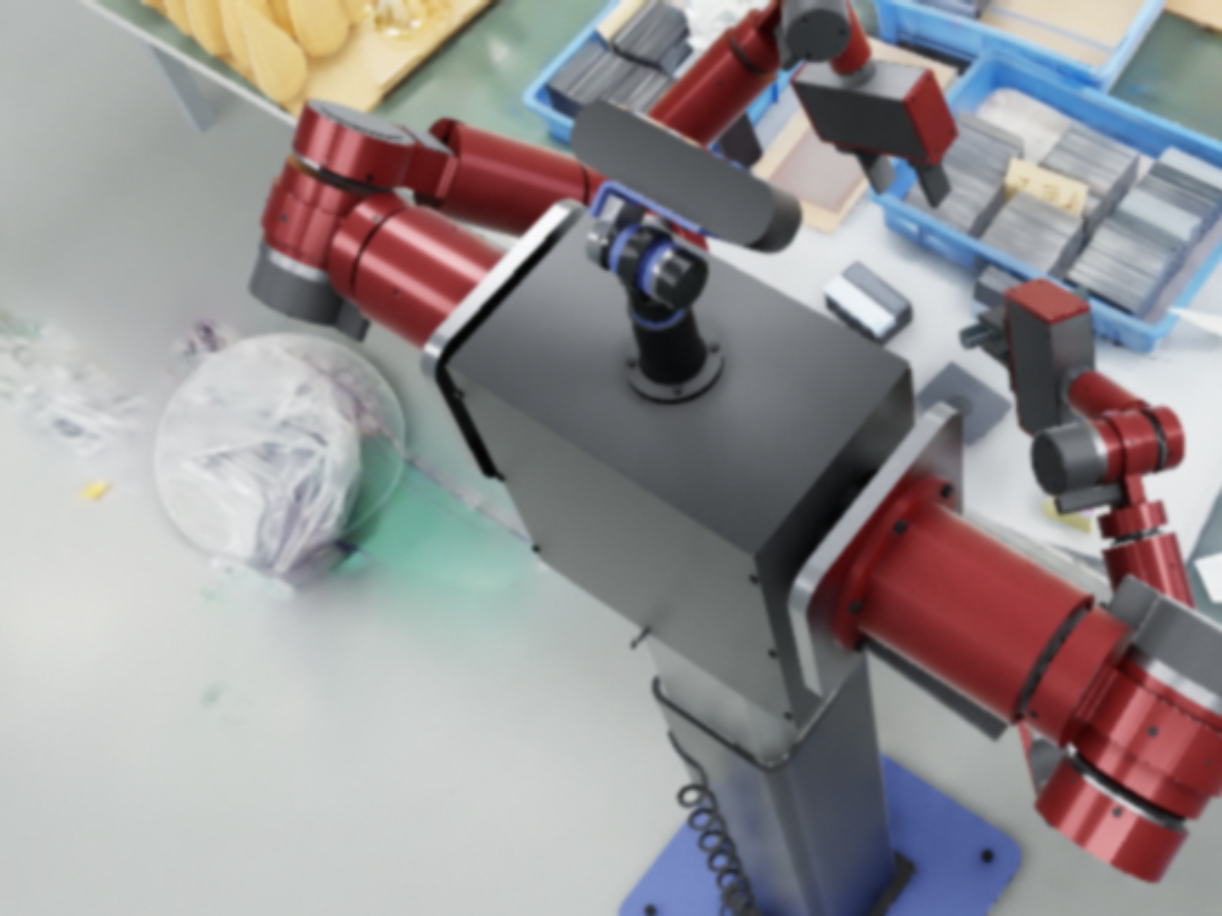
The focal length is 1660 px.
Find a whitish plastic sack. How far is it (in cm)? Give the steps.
Position in the image: (249, 488)
Opposite edges: (187, 537), (365, 359)
Apparent size = √((365 - 187)² + (537 - 359)²) = 252 px
True size ≈ 40.9 cm
Depth = focal length × true size / apparent size = 1660 × 40.9 / 252 = 269.4 cm
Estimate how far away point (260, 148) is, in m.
3.132
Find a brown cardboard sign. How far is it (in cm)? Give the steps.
Position in the image: (1035, 179)
Opposite edges: (1005, 178), (1083, 201)
Apparent size = √((1083 - 1005)² + (201 - 178)²) = 81 px
True size ≈ 9.2 cm
Depth = focal length × true size / apparent size = 1660 × 9.2 / 81 = 188.5 cm
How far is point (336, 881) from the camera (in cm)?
243.0
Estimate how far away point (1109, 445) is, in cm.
138.4
